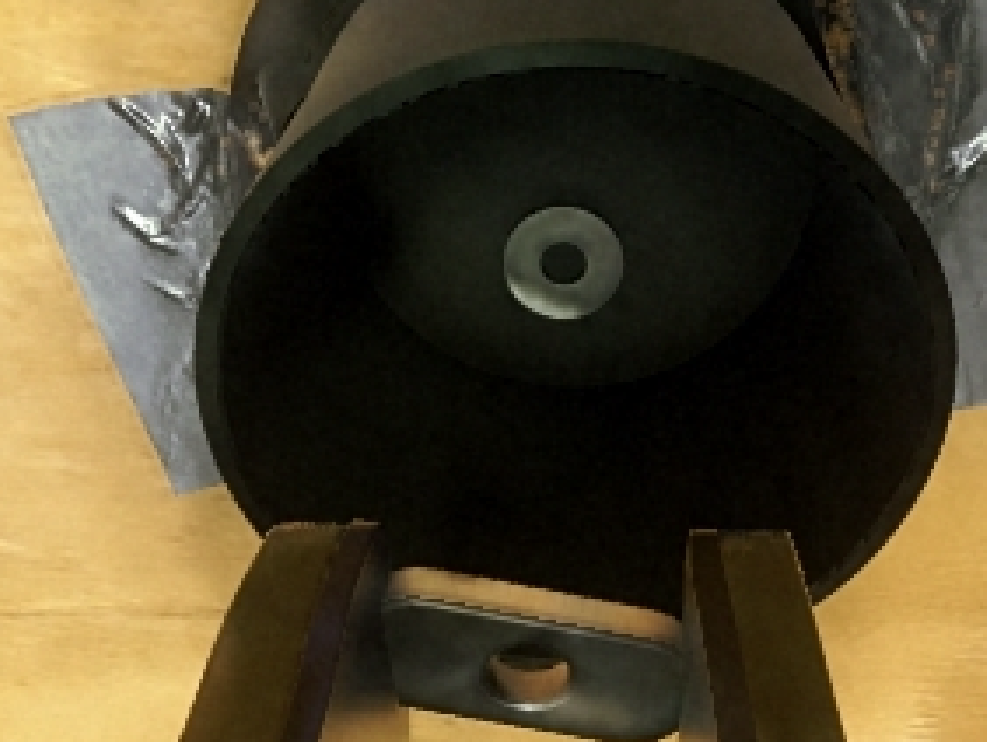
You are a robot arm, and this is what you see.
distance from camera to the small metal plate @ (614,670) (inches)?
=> 3.1 inches.
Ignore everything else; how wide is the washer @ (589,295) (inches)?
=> 0.8 inches.
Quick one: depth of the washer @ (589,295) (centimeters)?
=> 18.0 centimeters.
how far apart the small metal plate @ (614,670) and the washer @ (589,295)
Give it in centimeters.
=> 10.8 centimeters.
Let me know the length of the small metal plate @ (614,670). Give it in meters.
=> 0.020 meters.
